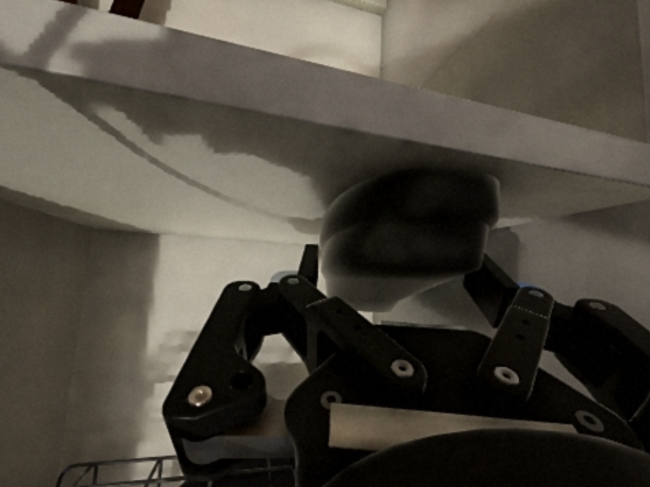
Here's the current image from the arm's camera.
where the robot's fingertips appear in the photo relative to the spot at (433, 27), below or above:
below
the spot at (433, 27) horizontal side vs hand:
right
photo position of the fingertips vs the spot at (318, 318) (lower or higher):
higher
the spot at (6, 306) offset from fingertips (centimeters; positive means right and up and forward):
[-27.7, -5.6, 0.8]
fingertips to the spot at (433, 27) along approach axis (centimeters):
23.3
